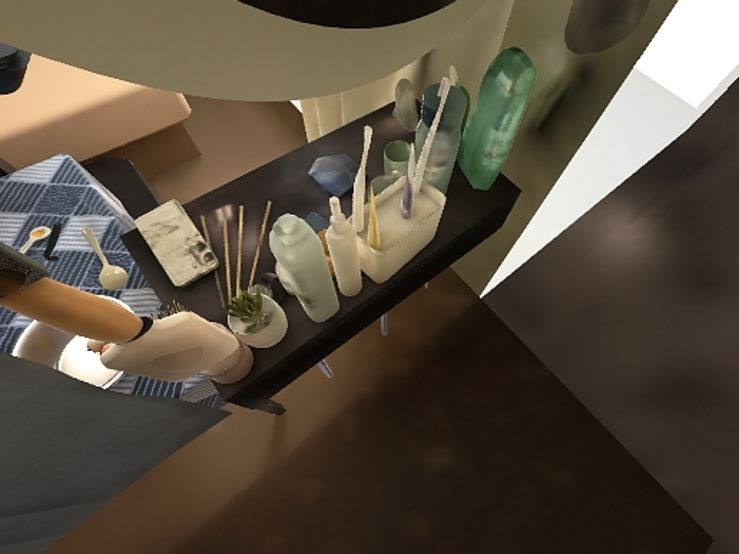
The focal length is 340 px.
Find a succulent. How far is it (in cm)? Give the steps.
Location: (254, 325)
Edge pixels: (233, 297), (278, 342)
Apparent size = √((278 - 233)² + (342 - 297)²) = 64 px
True size ≈ 9.2 cm
Distance = focal length · true size / apparent size = 340 · 9.2 / 64 = 48.9 cm
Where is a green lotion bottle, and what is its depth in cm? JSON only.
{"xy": [284, 242], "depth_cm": 36.2}
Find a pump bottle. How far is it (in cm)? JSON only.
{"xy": [341, 254], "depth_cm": 45.0}
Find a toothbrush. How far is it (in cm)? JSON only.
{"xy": [360, 208], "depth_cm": 49.6}
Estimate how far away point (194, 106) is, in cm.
183.7
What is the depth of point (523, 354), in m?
1.42
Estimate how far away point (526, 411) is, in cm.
132.8
